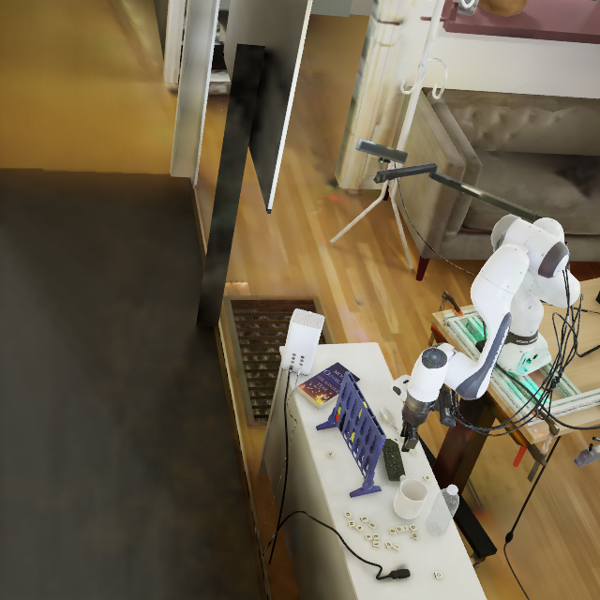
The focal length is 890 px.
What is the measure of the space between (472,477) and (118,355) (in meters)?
1.534

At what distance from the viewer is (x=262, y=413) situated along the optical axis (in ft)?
11.925

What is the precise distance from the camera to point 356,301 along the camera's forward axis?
428.9cm

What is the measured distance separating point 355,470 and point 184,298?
165.7 cm

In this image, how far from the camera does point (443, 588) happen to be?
2.427 m

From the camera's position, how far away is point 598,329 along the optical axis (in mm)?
3229

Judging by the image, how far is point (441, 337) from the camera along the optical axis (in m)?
3.142

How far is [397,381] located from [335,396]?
0.422 meters

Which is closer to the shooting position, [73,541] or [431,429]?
[73,541]

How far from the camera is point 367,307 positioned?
4271mm

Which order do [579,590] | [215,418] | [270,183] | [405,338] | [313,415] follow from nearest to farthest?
[313,415]
[270,183]
[579,590]
[215,418]
[405,338]

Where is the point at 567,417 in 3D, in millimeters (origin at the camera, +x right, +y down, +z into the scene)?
(854, 375, 2853)

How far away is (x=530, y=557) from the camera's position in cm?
331.1

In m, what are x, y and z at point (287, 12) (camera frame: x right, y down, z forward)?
(-0.040, -0.914, 2.846)

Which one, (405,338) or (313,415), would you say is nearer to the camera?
(313,415)

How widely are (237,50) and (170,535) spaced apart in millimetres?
1718

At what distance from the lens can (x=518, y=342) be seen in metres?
2.838
